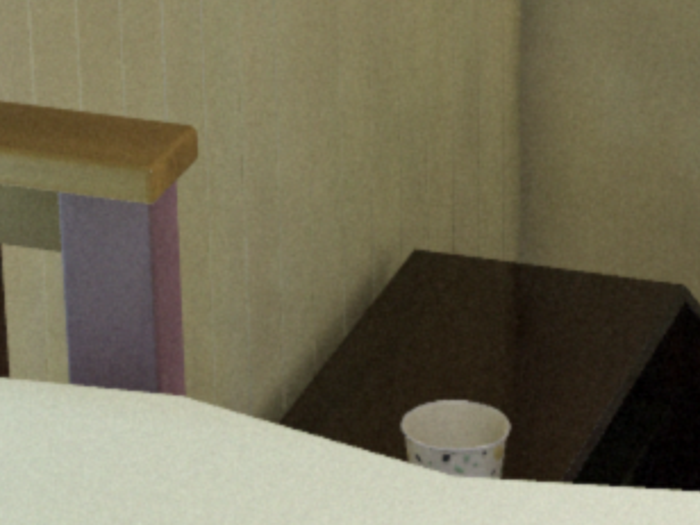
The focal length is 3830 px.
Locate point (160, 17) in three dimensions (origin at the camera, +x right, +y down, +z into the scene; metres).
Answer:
(-0.150, -0.194, 3.039)

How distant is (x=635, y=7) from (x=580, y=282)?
475 mm

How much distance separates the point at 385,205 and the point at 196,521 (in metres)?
1.838

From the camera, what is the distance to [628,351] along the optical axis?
3480 mm

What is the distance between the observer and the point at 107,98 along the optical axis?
295.1 centimetres

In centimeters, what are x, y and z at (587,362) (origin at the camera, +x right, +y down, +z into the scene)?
(21.5, 9.0, 346.0)

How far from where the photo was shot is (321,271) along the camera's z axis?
350.2 cm

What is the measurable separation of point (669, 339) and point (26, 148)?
1727mm

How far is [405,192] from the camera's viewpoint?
3720 millimetres

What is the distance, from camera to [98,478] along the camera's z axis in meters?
1.871

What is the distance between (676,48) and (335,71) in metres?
0.632

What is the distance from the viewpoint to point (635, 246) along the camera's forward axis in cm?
410.0

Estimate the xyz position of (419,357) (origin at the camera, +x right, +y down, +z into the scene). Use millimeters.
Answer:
(63, 86, 3472)

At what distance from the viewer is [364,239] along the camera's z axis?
361.4 cm

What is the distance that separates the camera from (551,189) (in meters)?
4.108

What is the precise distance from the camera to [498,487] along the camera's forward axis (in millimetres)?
1866
